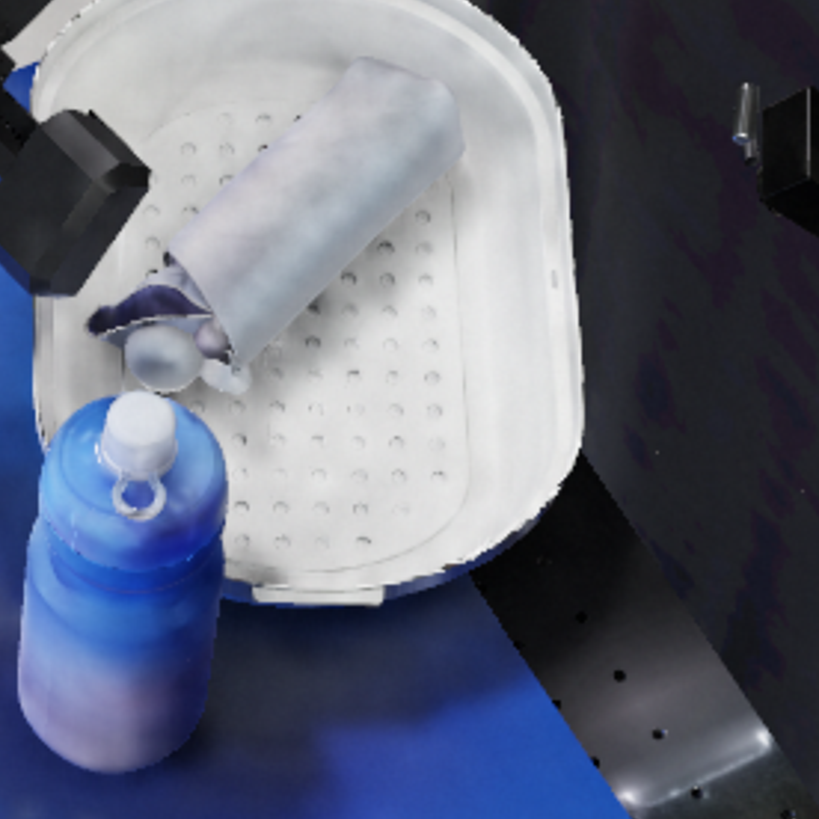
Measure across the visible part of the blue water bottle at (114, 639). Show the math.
True size ≈ 7.4 cm
Edge pixels: (21, 626), (213, 653)
Size in the image = √((213 - 21)² + (653 - 626)²) = 194 px
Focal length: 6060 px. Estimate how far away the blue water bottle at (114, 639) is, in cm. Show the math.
Depth = focal length · true size / size in the image = 6060 · 7.4 / 194 = 231.2 cm
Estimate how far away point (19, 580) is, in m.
2.406
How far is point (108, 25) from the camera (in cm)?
250.5
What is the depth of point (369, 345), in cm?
247.6
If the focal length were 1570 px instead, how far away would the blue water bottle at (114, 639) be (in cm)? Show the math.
Depth = focal length · true size / size in the image = 1570 · 7.4 / 194 = 59.9 cm
